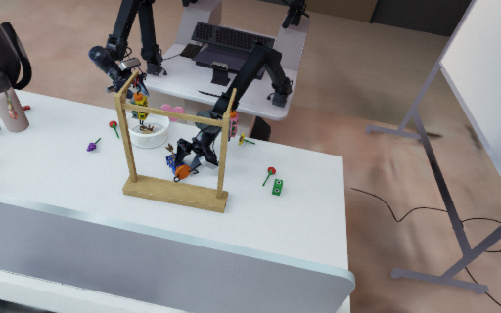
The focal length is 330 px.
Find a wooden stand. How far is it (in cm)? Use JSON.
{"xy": [138, 184], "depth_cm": 105.0}
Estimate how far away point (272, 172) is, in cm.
117.2
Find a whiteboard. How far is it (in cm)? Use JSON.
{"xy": [482, 41], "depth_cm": 176.5}
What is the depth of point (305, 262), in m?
0.584
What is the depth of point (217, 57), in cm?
168.7
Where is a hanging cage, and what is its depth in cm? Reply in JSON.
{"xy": [137, 99], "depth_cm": 94.9}
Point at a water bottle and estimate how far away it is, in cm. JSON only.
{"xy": [11, 110], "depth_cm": 109.7}
